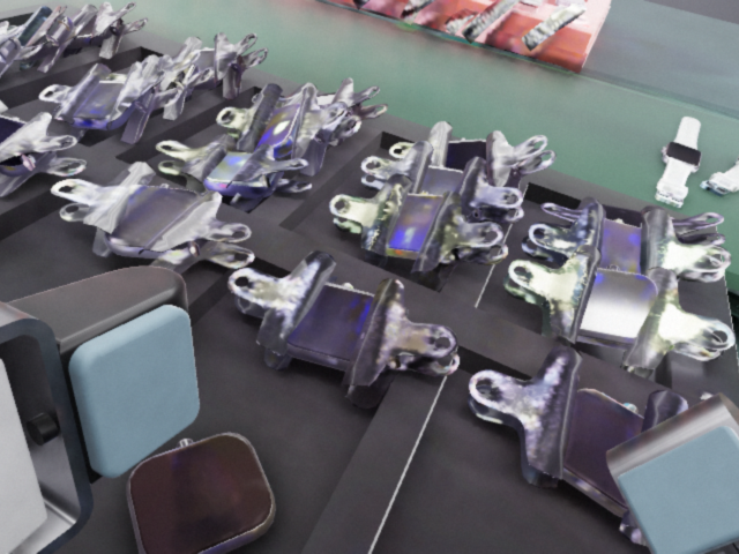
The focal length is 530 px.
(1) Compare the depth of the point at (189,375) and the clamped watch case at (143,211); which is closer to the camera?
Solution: It looks like the point at (189,375) is nearer.
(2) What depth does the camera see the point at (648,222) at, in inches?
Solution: Around 12in.
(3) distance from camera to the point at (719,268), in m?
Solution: Depth: 0.28m.
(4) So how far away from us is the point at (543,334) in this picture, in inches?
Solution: About 11in.
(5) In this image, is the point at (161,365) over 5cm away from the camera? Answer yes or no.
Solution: yes
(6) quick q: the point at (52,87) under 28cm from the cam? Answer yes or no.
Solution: no
